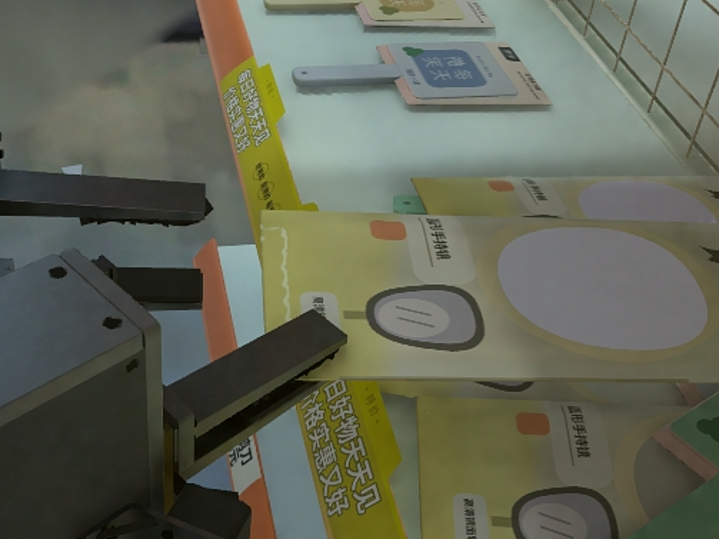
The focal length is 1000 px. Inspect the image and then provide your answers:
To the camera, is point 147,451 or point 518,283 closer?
point 147,451

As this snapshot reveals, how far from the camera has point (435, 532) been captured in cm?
45.1

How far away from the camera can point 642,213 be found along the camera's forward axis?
0.646m

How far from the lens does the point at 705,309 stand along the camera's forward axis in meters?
0.429

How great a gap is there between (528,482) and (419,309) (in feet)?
0.383

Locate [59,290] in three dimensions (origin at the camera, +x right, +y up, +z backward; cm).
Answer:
(-8.4, -0.6, -27.8)

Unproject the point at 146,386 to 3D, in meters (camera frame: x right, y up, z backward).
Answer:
(-0.061, -0.033, -0.284)

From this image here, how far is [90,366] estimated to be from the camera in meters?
0.261

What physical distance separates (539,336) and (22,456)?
0.217 m

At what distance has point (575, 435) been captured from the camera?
49.0cm

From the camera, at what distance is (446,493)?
1.521 feet

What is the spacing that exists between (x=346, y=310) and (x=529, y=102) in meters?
0.416

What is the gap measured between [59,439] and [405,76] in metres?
0.556

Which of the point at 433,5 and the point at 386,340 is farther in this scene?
the point at 433,5

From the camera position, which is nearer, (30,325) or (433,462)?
(30,325)

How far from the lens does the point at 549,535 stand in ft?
1.479

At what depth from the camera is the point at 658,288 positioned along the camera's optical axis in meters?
0.436
